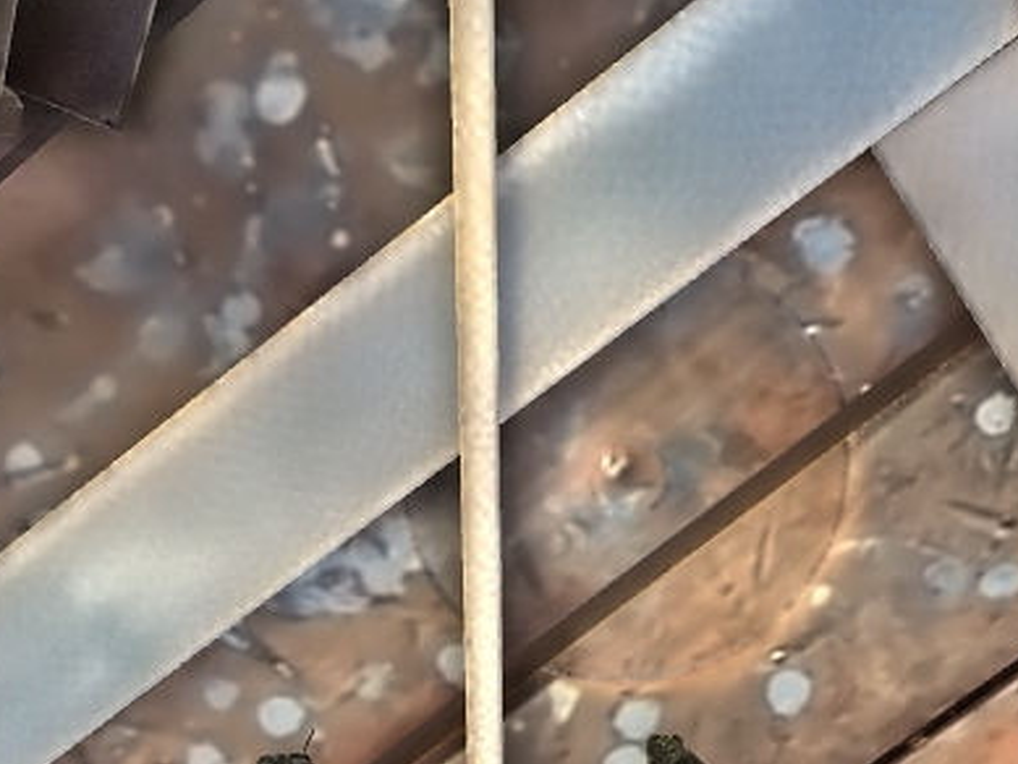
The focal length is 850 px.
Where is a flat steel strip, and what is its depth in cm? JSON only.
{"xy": [166, 561], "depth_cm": 17.8}
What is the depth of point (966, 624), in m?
0.192
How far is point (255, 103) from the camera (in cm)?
16.3
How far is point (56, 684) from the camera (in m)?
0.183
